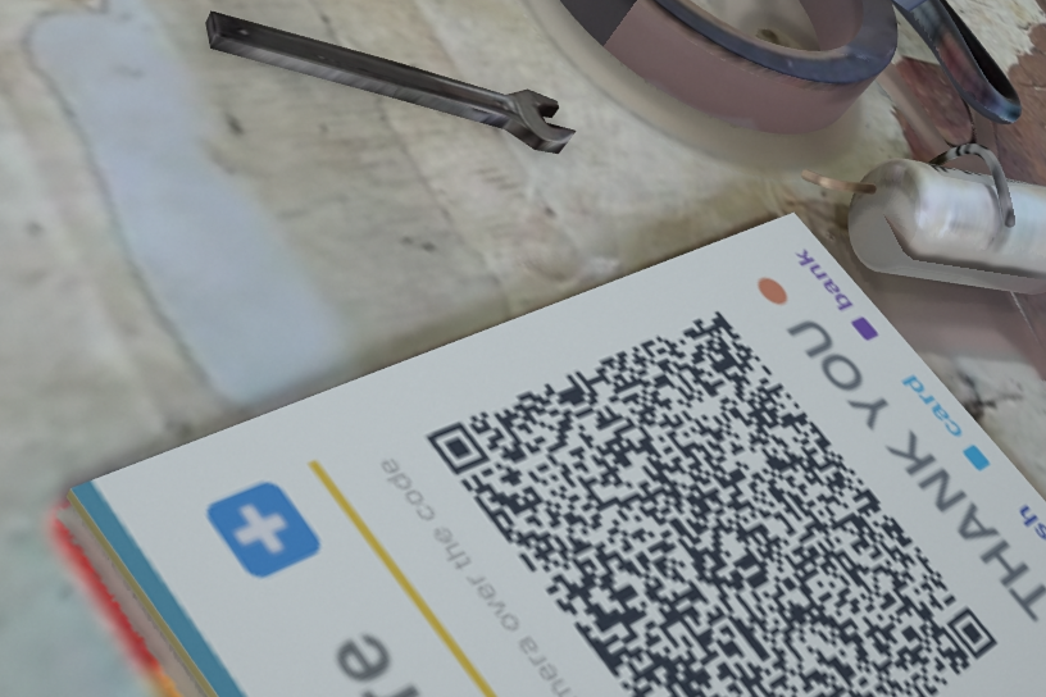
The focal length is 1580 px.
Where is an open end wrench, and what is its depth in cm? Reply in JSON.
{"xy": [299, 58], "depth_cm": 36.3}
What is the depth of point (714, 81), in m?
0.42
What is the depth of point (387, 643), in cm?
27.4
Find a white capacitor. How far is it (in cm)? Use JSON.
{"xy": [1012, 229], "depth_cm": 41.4}
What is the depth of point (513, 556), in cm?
29.9
